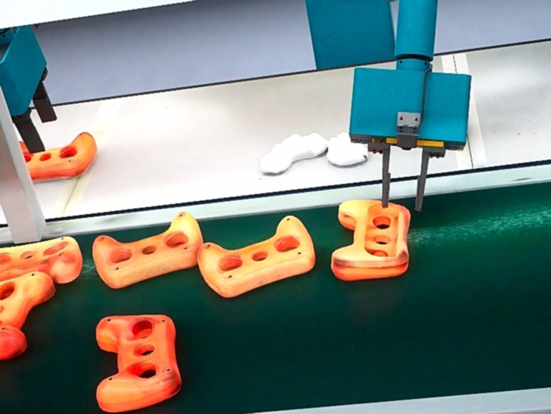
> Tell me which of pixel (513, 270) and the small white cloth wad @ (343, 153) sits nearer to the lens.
pixel (513, 270)
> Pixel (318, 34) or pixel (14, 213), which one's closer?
pixel (14, 213)
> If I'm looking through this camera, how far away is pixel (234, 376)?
112 centimeters
